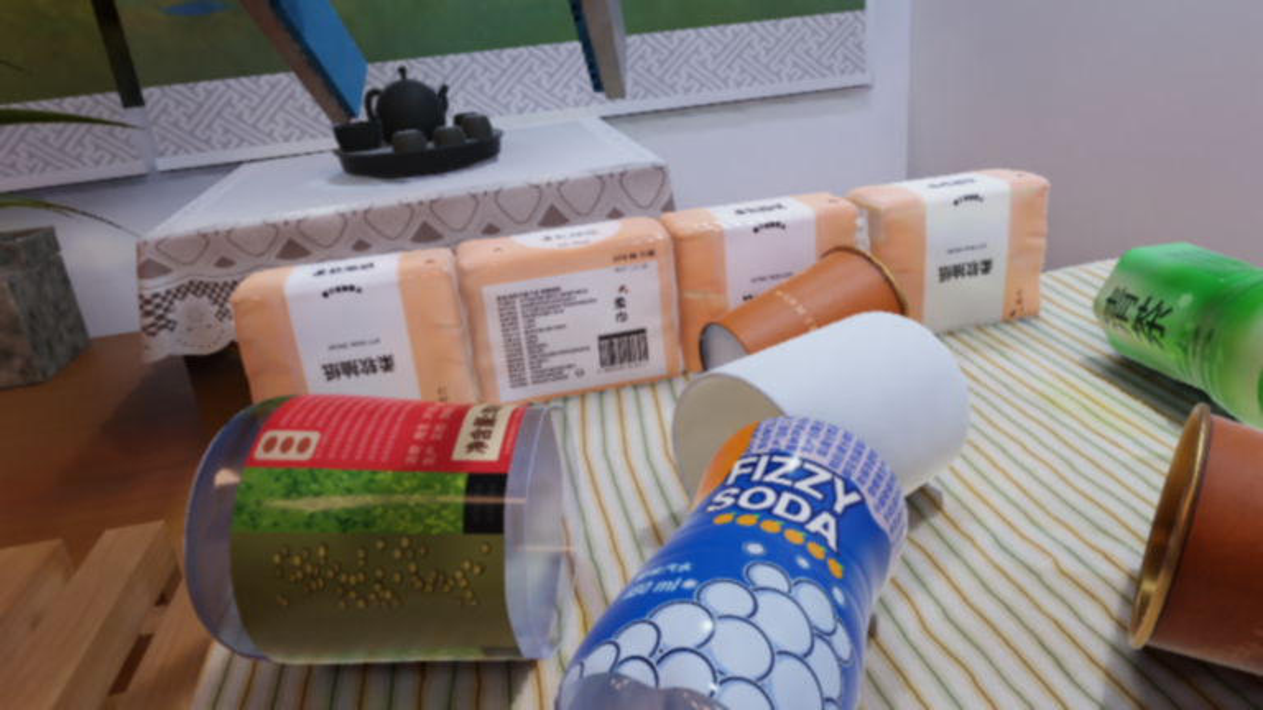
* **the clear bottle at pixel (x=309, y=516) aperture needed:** 8.1 cm
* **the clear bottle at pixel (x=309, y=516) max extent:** 13.0 cm
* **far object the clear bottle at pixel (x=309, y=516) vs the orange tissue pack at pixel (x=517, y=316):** the orange tissue pack
